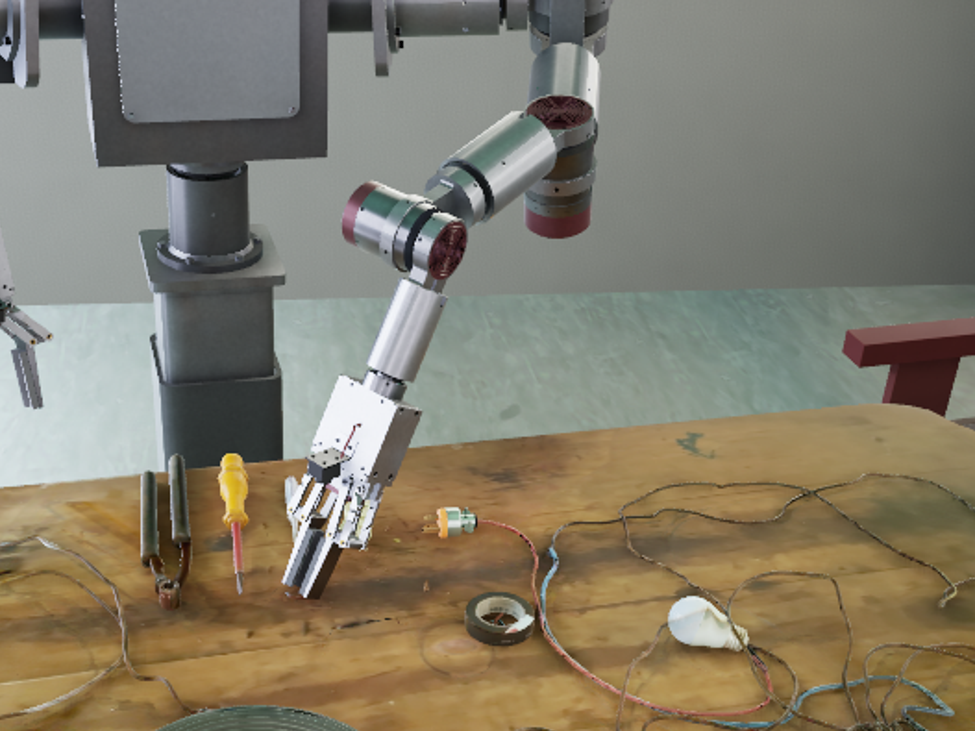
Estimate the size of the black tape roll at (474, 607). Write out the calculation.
True span ≈ 6.8 cm
Edge pixels: (464, 619), (534, 619)
Span in the image = 534 − 464 = 70 px
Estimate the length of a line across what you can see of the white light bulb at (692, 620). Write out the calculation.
True span ≈ 6.0 cm
Edge pixels: (668, 617), (730, 625)
Span in the image = √((730 − 668)² + (625 − 617)²) = 63 px
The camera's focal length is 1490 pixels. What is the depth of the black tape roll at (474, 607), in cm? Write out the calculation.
Depth = focal length × true span / span in the image = 1490 × 6.8 / 70 = 144.7 cm
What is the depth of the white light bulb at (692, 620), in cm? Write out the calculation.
Depth = focal length × true span / span in the image = 1490 × 6.0 / 63 = 141.9 cm
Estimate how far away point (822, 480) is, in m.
1.72
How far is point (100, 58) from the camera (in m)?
1.67
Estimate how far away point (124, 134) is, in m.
1.72
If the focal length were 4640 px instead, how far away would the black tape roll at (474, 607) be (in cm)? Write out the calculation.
Depth = focal length × true span / span in the image = 4640 × 6.8 / 70 = 450.7 cm
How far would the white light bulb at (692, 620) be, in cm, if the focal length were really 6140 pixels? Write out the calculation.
Depth = focal length × true span / span in the image = 6140 × 6.0 / 63 = 584.8 cm
